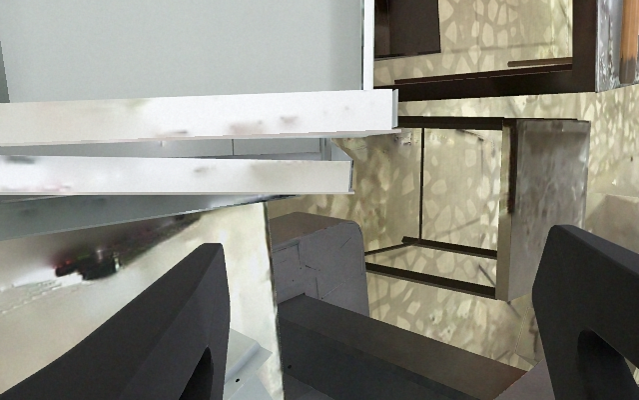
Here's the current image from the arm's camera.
Q: In 3D, how far are the fingertips from the spot at [284, 77]? A rough figure will do.
A: 20 cm
Q: In 3D, how far are the fingertips from the spot at [5, 55]? A rough figure will do.
A: 26 cm
Q: In 3D, how far are the fingertips from the spot at [134, 96]? A rough figure will do.
A: 23 cm
